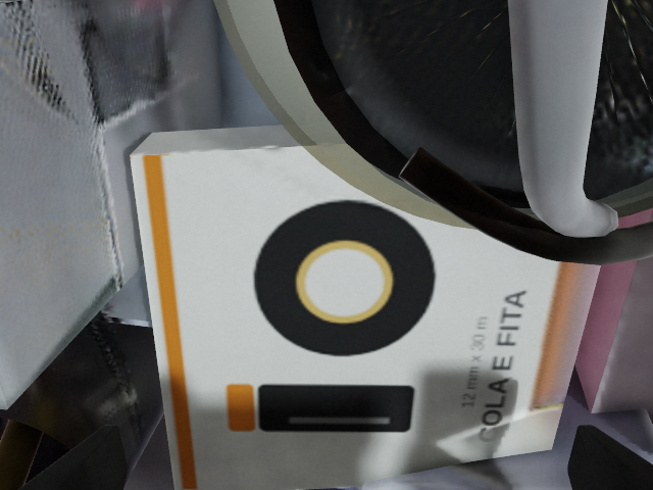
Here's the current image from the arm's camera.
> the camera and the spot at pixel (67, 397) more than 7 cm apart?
Yes
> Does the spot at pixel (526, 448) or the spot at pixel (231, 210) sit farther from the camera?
spot at pixel (526, 448)
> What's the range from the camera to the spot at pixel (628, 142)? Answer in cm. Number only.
7.0
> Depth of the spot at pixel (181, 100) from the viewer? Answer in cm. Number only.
18.3
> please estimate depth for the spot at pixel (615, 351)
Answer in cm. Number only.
15.7
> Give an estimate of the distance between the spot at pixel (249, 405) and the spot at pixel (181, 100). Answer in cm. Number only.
9.6
